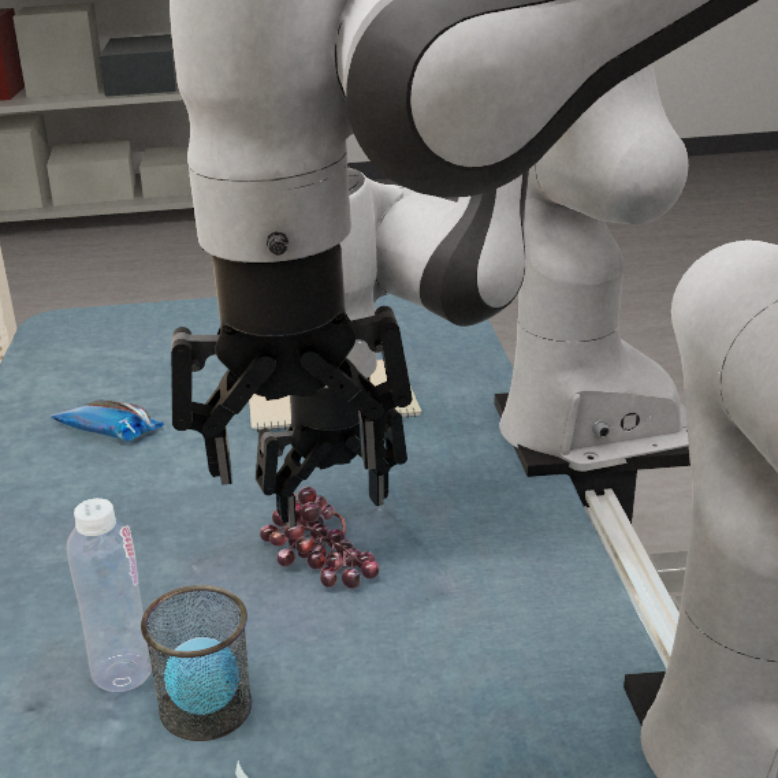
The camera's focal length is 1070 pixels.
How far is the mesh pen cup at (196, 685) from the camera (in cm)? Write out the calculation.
True size ≈ 12.5 cm
Edge pixels: (192, 585), (199, 740)
Size in pixels = √((199 − 192)² + (740 − 585)²) = 155 px
Depth = focal length × true size ÷ size in pixels = 1070 × 12.5 ÷ 155 = 86.3 cm
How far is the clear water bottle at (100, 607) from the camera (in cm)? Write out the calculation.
True size ≈ 5.2 cm
Edge pixels: (79, 612), (141, 600)
Size in pixels = √((141 − 79)² + (612 − 600)²) = 63 px
Depth = focal length × true size ÷ size in pixels = 1070 × 5.2 ÷ 63 = 88.3 cm
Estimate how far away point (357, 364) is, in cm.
94.4
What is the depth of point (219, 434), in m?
0.67
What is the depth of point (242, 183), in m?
0.56
